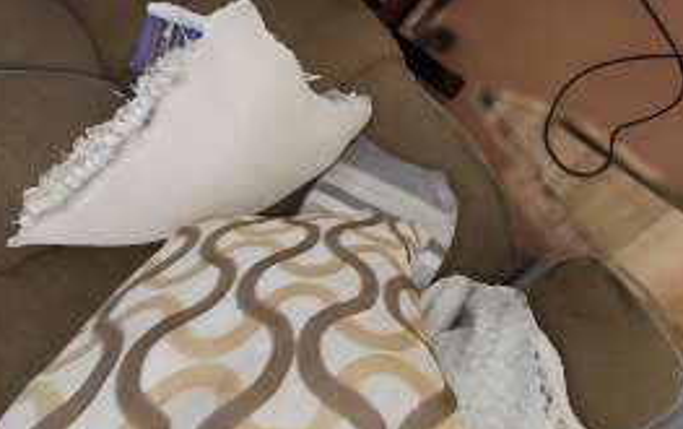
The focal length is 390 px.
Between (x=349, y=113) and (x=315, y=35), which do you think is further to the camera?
(x=315, y=35)

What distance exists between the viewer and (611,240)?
1011mm

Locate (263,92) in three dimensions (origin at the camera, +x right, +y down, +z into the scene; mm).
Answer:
(-91, -157, 524)

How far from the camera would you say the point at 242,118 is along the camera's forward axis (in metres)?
0.535

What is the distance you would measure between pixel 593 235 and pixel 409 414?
3.303 feet

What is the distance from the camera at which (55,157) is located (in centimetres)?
86.8

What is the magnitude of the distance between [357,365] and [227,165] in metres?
0.349

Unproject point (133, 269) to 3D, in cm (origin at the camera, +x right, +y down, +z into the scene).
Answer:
(-36.3, 9.9, 79.2)

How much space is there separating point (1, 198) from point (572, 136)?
52.19 inches

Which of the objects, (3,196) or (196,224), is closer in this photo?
(196,224)

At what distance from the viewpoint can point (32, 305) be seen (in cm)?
73.2

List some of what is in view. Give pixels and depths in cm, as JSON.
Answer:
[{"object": "fringed pillow", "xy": [211, 152], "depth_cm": 55.7}]

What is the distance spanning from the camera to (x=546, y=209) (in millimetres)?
1092

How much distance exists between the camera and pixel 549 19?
112.3 cm

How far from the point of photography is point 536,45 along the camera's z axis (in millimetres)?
1135

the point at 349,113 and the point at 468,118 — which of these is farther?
the point at 468,118

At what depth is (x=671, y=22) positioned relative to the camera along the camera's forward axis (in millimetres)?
977

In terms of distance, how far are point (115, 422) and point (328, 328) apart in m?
0.194
